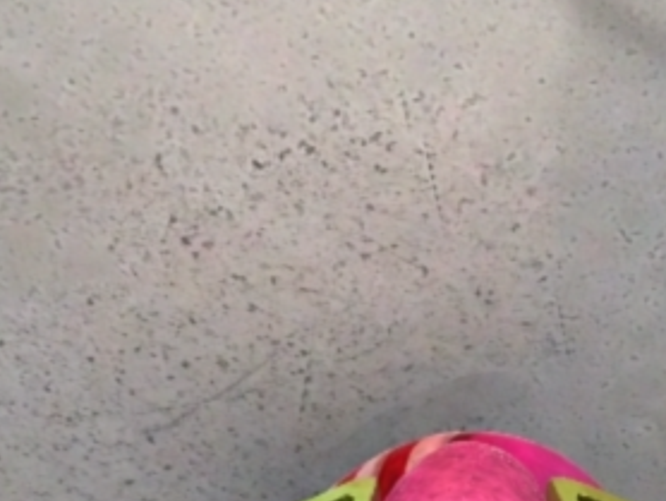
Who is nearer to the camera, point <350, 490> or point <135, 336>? point <350, 490>
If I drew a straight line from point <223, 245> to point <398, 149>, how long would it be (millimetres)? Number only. 73
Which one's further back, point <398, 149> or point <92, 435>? point <92, 435>
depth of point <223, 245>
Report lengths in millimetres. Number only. 243
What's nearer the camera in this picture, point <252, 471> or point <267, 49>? point <267, 49>
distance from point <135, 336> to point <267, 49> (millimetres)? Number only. 124
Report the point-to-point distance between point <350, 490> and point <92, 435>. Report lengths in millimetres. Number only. 200
